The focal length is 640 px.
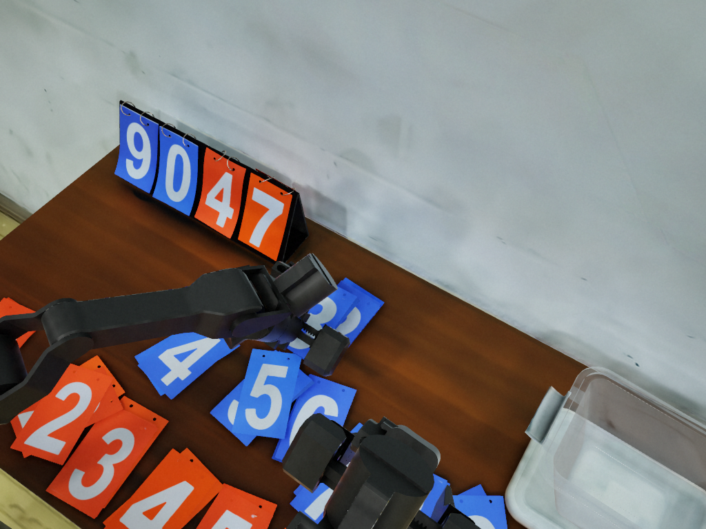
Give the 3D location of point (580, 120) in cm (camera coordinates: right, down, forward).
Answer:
(27.4, -17.4, 77.4)

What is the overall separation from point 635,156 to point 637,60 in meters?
0.125

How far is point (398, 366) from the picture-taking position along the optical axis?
3.330ft

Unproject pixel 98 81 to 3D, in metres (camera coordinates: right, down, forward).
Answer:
(-0.506, -0.365, 1.276)

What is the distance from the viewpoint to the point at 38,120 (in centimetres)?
153.3

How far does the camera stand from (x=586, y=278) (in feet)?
3.105

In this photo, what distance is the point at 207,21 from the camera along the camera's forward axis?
99.4 cm

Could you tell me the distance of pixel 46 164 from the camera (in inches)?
66.22

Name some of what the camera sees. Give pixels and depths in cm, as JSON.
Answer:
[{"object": "orange card", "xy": [118, 441], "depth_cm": 90.1}, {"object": "flip scoreboard", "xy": [280, 222], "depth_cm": 104.3}, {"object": "blue card", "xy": [221, 411], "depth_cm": 93.8}]

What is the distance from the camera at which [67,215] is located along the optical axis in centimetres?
112.5

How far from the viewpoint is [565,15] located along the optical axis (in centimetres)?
69.6

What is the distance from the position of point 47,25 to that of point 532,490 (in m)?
1.197

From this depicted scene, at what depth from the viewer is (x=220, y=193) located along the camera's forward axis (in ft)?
3.515

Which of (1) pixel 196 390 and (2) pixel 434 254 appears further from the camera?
(2) pixel 434 254

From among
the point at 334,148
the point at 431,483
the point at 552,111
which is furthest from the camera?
the point at 334,148

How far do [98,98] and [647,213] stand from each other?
1.067 metres

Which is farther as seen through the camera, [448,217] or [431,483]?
[448,217]

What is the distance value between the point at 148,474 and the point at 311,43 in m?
0.647
